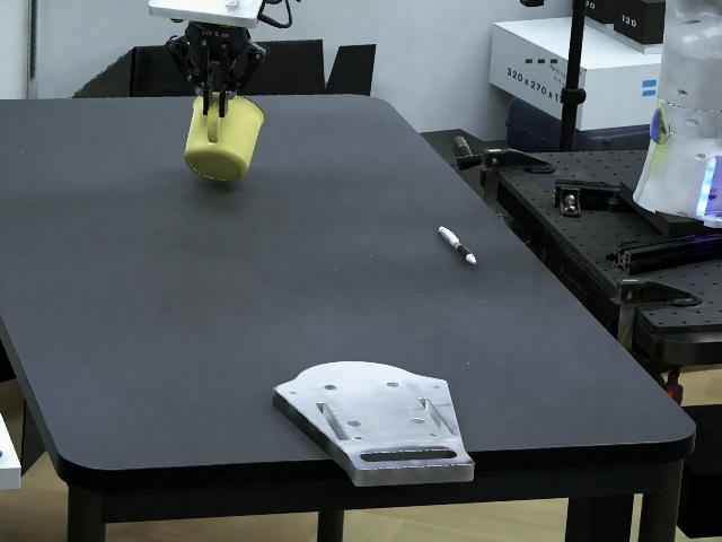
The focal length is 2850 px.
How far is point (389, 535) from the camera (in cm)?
451.0
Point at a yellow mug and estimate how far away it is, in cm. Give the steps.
Position in the image: (217, 137)
Edge pixels: (189, 130), (256, 142)
Apparent size = sqrt((256 - 189)**2 + (142 - 130)**2) = 68 px
Actual size ~ 8.8 cm
Depth = focal length * actual size / apparent size = 2850 * 8.8 / 68 = 368.8 cm
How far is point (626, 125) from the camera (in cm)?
502.6
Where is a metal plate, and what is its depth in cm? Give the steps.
Position in the image: (416, 437)
Edge pixels: (297, 426), (456, 419)
Apparent size = sqrt((456 - 297)**2 + (426 - 419)**2) = 159 px
Actual size ~ 16.7 cm
Depth = focal length * actual size / apparent size = 2850 * 16.7 / 159 = 299.3 cm
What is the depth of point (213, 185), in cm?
374.8
